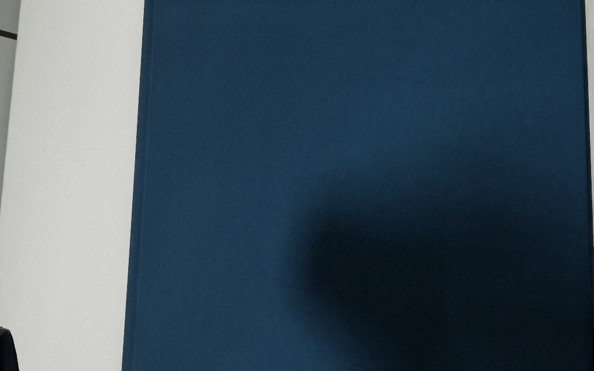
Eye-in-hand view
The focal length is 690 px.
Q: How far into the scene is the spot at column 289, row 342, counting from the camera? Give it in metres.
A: Its depth is about 0.165 m.
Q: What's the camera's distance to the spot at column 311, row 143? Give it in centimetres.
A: Estimated at 16.8 cm.
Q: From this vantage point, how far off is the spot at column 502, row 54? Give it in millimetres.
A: Close to 133 mm.
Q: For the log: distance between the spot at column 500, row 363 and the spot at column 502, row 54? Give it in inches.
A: My estimate is 2.3 in.
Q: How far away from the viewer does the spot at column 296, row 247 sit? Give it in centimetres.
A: It's about 16.7 cm away.
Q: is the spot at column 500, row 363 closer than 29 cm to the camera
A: yes
